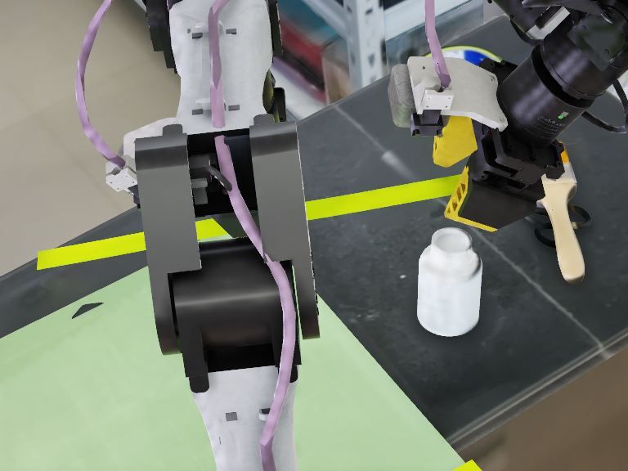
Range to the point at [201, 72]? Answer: 1.04 m
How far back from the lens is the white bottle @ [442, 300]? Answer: 1.41 m
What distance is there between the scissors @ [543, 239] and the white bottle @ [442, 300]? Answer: 0.14 m
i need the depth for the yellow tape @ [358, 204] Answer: 1.37 m
